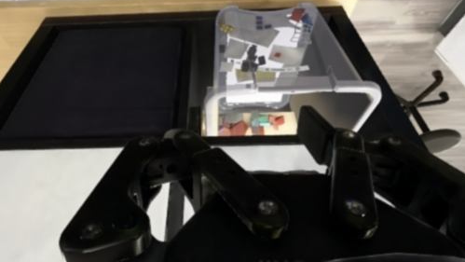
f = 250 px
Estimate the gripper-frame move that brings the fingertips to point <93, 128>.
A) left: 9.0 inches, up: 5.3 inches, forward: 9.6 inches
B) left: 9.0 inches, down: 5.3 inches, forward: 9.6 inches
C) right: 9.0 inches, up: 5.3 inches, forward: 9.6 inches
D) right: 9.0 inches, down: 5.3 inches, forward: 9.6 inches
B)
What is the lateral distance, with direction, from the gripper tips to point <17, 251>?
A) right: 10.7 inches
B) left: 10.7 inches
B)
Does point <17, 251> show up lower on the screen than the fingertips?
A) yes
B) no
A)
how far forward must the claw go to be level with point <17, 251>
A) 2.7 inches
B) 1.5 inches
A)
